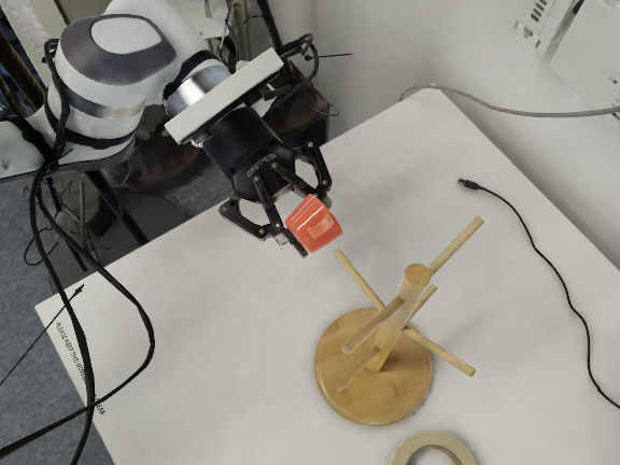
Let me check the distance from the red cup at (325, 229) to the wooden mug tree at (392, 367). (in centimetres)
roughly 29.0 cm
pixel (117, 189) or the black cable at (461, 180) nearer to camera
the black cable at (461, 180)
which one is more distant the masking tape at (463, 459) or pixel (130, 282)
pixel (130, 282)
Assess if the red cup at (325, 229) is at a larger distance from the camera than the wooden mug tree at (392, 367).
no
